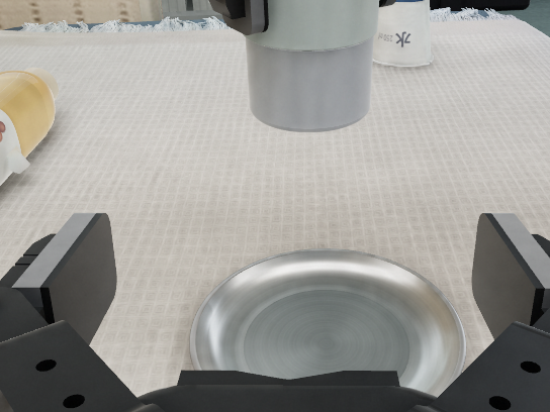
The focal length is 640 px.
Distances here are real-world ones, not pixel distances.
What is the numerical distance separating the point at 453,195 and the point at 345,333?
6.61 inches

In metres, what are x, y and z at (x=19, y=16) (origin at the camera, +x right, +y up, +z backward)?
(-0.374, 0.278, -0.944)

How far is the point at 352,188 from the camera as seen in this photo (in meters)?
0.470

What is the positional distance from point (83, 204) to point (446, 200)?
261 millimetres

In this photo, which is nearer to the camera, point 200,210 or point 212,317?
point 212,317

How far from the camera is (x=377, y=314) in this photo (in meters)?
0.348

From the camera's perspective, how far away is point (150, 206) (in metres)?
0.459

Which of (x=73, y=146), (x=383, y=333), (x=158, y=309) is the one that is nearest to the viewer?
(x=383, y=333)

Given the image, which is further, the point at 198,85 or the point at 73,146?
the point at 198,85

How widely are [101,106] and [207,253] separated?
0.913 feet

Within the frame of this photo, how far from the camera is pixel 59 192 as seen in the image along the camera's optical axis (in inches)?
18.94

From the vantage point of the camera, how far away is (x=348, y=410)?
0.082 metres

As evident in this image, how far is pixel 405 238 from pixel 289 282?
89 millimetres

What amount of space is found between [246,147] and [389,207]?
14.5 centimetres

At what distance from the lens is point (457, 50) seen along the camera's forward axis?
72.5 cm

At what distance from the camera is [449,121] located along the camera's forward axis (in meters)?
0.563

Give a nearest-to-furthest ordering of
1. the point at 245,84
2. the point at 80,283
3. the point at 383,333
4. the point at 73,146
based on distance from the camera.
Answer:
the point at 80,283 → the point at 383,333 → the point at 73,146 → the point at 245,84

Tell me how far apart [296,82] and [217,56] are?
53.1 cm

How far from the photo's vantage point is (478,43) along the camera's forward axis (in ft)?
2.442

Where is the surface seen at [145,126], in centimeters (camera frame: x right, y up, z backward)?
(-11.7, 7.1, -57.7)

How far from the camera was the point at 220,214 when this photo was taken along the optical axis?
1.463 feet

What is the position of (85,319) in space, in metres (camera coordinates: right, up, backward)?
(-0.039, -0.023, -0.132)

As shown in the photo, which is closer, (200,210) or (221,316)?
(221,316)
